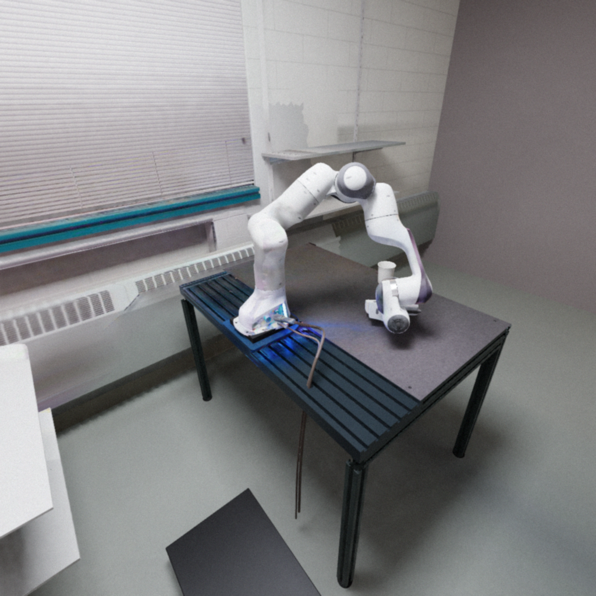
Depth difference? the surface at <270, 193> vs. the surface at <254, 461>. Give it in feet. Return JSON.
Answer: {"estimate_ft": 1.7}
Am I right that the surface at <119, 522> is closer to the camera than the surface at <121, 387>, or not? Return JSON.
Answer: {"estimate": true}
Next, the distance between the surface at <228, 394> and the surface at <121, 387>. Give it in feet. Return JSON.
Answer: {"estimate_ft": 2.1}
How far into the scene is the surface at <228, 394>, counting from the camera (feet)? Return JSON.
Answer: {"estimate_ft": 6.7}
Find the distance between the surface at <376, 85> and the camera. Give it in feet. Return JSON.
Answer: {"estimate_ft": 8.0}
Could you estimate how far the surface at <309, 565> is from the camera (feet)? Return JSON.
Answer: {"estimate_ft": 4.1}
